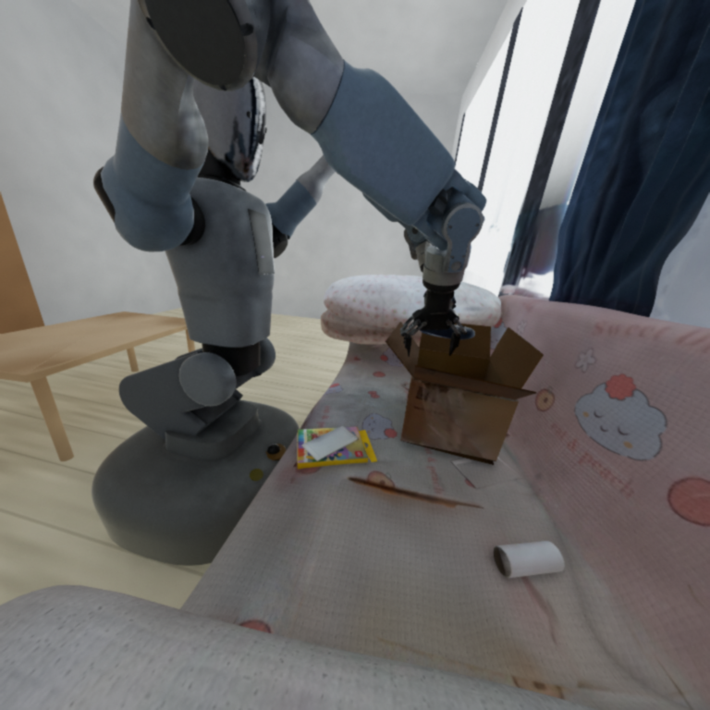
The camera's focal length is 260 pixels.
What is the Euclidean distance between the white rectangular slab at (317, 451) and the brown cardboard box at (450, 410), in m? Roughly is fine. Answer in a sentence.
As the crow flies, the white rectangular slab at (317, 451) to the brown cardboard box at (450, 410) is 0.35 m.
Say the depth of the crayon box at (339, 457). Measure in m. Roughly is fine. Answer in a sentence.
The distance from the camera to the crayon box at (339, 457) is 0.63 m.
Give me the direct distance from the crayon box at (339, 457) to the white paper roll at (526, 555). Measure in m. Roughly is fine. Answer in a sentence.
The white paper roll at (526, 555) lies at a distance from the crayon box at (339, 457) of about 0.39 m.
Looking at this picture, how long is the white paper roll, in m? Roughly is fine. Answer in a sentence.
The overall length of the white paper roll works out to 0.11 m.
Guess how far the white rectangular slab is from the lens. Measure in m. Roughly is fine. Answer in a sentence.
The distance between the camera and the white rectangular slab comes out to 0.63 m.
